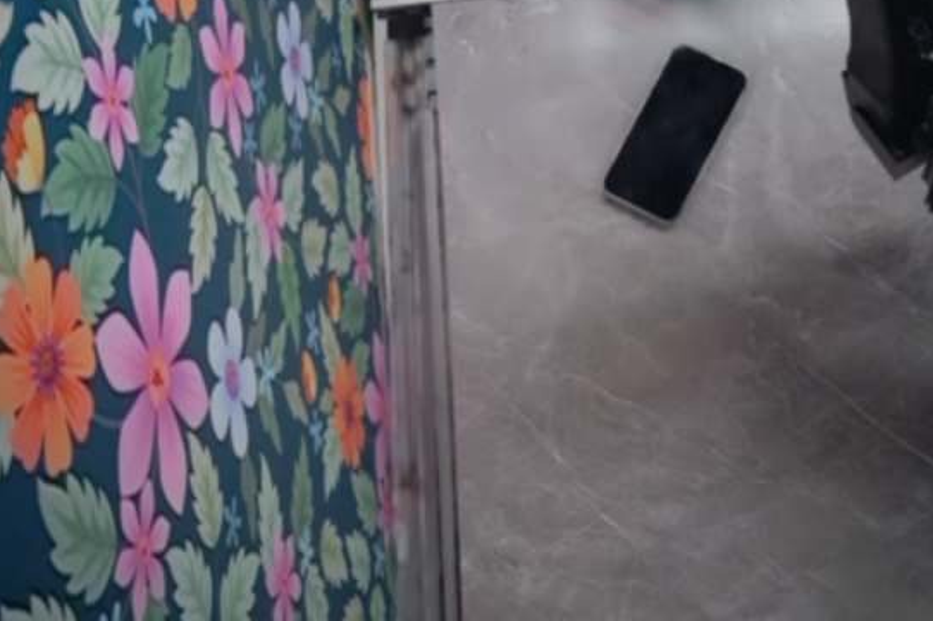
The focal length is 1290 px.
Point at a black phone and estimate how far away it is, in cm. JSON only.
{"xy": [711, 95], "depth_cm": 108.9}
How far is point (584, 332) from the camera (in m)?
1.073
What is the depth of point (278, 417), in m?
0.847
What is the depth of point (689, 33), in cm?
111.2
